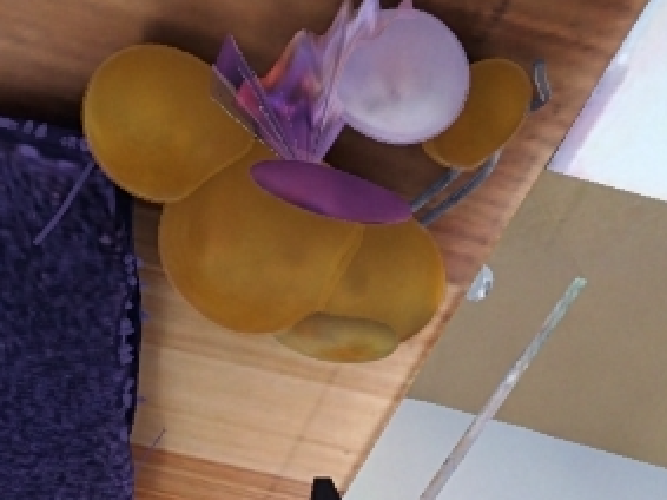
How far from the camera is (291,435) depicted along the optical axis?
0.611 ft

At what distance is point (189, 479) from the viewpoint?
0.192 metres

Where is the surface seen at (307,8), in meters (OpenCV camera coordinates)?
(-0.004, -0.036, 0.133)

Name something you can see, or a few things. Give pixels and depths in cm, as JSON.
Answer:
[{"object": "yellow brown plush toy", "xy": [288, 244], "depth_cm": 12.8}]

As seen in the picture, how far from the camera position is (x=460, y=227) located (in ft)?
0.521

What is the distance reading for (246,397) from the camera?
0.179 meters

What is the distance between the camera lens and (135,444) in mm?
184

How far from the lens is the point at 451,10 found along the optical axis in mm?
136

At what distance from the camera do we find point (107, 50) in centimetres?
13.3

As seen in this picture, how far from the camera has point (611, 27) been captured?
0.460 ft
